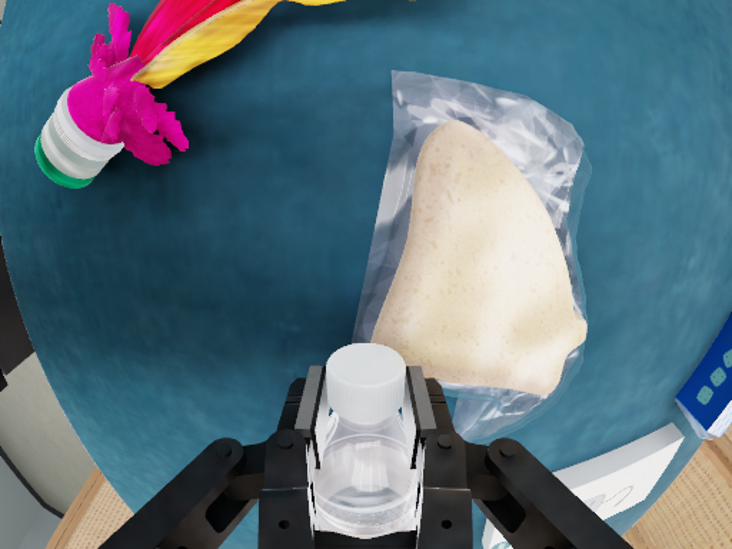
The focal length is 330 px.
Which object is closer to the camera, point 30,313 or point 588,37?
point 588,37

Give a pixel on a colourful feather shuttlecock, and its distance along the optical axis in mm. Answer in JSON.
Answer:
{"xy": [83, 123], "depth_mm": 87}

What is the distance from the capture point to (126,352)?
0.549 ft

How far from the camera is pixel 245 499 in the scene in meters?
0.08

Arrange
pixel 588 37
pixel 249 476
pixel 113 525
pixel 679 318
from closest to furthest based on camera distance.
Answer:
pixel 249 476 → pixel 588 37 → pixel 679 318 → pixel 113 525

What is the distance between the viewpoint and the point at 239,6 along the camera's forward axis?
81 millimetres

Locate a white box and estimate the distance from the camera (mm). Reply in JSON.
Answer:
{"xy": [611, 486], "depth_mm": 190}

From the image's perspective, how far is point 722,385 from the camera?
14.1 cm

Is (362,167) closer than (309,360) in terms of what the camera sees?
Yes

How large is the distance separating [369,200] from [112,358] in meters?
0.19

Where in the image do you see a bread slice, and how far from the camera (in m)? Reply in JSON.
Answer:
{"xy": [511, 346], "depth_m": 0.137}

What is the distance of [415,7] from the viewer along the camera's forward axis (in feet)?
0.35

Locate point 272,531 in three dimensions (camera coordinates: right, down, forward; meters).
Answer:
(-0.021, 0.056, 0.056)

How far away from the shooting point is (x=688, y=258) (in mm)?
142

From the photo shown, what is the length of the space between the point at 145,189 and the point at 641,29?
10.63 inches

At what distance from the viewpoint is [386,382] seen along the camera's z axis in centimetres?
11.3

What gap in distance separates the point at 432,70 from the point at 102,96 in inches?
5.26

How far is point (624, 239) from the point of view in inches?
5.49

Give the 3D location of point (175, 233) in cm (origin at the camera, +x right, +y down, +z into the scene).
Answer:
(-9.2, -2.0, 14.1)

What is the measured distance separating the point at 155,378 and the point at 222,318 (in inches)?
2.99
